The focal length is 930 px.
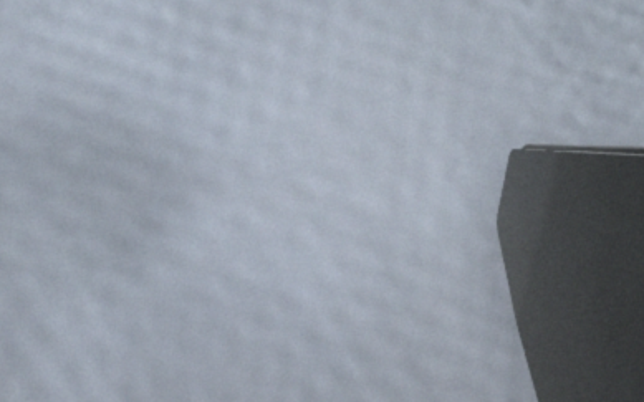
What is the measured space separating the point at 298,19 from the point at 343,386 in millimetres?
53

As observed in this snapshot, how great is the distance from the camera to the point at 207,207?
132 mm

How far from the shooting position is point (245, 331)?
13.1 cm

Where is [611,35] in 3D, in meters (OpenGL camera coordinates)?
(0.042, 0.024, -0.135)

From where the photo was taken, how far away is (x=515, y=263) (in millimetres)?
95

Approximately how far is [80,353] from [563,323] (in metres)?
0.075

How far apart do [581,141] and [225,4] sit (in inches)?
2.18

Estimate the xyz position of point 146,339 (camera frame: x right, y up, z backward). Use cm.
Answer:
(-2.4, -1.9, -13.0)

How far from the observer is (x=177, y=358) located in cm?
13.0

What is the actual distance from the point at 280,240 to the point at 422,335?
0.93 inches

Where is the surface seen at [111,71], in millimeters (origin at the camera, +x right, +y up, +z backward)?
(-31, 19, -134)

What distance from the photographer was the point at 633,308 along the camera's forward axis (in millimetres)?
64

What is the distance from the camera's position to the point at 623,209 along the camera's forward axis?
0.211ft

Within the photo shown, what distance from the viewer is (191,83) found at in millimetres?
134

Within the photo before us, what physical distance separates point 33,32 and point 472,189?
6.8 centimetres

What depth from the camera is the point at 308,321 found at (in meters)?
0.131

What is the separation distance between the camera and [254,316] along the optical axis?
0.131 m
